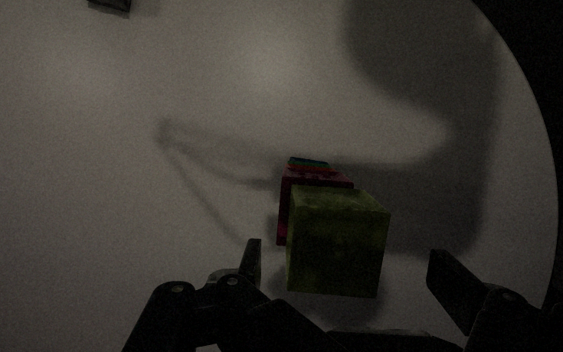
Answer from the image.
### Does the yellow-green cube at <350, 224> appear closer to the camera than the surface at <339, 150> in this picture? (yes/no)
yes

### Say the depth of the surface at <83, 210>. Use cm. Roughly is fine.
46 centimetres

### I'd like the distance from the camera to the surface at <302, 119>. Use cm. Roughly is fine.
42 centimetres

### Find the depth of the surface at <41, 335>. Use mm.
503 millimetres

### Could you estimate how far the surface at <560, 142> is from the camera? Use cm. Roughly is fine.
114 centimetres

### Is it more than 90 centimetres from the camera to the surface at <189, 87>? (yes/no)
no

